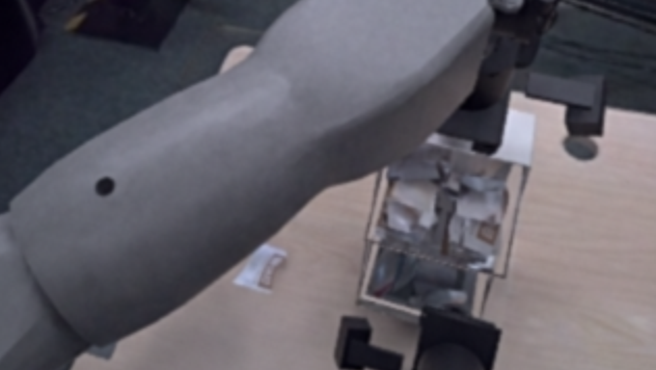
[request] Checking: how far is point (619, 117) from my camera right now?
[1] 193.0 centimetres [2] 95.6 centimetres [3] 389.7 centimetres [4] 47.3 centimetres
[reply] 2
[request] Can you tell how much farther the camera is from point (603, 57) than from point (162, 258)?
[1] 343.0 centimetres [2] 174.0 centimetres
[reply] 2
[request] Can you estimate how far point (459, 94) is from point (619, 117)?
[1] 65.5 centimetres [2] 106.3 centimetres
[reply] 1
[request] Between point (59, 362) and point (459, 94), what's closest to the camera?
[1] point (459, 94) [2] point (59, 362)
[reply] 2
